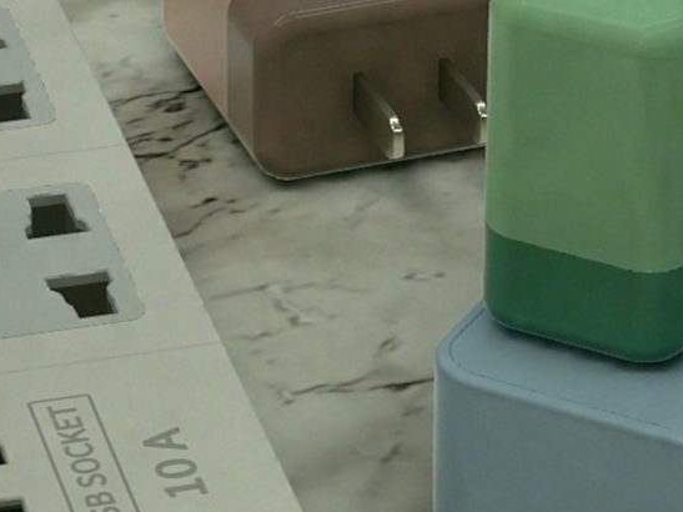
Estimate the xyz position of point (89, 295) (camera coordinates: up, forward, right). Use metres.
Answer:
(-0.005, 0.566, -0.031)

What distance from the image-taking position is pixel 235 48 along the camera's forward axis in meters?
0.644

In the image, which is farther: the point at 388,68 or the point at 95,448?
the point at 388,68

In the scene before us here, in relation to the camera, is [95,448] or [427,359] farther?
[427,359]

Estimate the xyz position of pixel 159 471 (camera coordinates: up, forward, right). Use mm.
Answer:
(-24, 527, -21)

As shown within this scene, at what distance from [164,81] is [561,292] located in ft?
0.450

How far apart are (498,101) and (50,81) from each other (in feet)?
0.280

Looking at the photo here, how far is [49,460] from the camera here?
0.529 m

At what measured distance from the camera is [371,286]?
0.624 m

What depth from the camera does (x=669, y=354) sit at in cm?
55.0

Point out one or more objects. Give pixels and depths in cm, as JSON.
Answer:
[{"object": "green plug", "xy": [658, 219], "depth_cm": 54.0}]

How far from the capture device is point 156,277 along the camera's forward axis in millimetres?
564

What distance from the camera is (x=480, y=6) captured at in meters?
0.642

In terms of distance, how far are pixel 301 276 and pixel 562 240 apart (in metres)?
0.086

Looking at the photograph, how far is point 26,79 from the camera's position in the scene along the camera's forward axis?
0.607 metres

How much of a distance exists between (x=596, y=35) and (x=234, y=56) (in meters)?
0.122

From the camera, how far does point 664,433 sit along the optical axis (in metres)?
0.540
